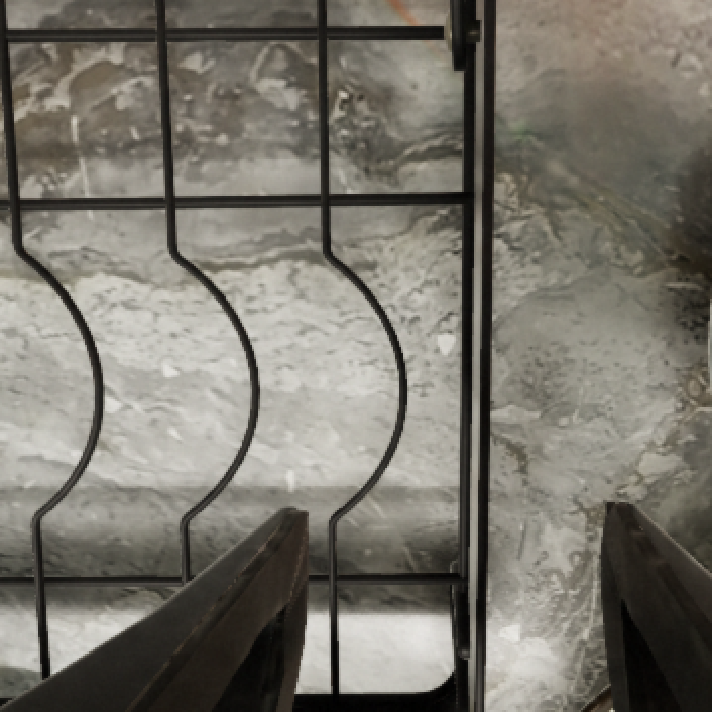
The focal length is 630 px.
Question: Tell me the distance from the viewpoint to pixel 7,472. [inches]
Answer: 7.7

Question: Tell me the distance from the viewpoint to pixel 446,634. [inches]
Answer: 7.1

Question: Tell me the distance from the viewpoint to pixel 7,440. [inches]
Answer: 7.7

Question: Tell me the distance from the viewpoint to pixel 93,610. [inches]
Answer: 7.8

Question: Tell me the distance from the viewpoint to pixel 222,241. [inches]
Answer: 7.0

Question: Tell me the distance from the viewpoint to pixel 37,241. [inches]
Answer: 7.3

